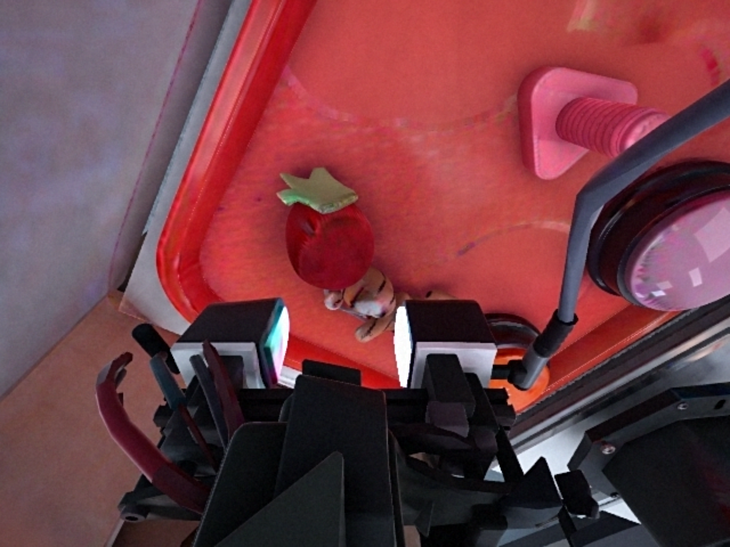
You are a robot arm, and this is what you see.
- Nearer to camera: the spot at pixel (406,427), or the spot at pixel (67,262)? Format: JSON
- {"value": "spot at pixel (406,427)"}
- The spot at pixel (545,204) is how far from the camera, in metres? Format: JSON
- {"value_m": 0.183}
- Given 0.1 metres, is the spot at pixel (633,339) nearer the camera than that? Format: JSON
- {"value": false}
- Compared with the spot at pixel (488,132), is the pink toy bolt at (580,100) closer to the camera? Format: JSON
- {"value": true}
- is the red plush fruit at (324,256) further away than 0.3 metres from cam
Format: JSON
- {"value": false}
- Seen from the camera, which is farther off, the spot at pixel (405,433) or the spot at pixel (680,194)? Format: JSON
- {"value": "spot at pixel (680,194)"}
